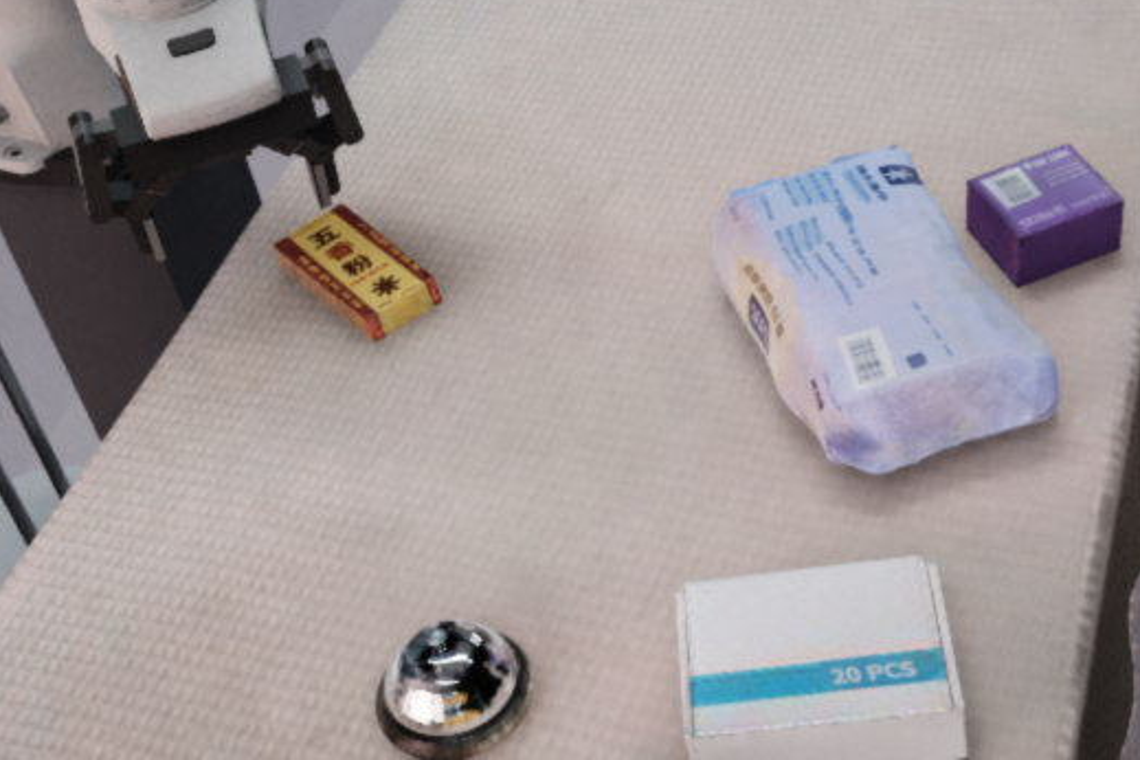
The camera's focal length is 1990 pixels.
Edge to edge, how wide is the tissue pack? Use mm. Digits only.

125

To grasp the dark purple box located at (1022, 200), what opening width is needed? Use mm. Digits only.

87

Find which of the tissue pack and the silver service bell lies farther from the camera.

tissue pack

